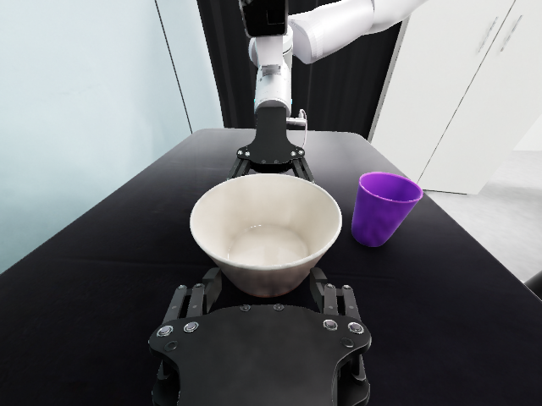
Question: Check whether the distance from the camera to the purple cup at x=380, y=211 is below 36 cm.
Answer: Yes

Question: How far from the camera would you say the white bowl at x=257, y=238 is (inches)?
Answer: 8.7

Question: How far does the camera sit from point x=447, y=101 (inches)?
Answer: 46.7

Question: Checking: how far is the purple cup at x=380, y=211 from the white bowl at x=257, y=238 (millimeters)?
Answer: 141

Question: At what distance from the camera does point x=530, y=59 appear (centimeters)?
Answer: 100.1

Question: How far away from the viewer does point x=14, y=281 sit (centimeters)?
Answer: 21.2

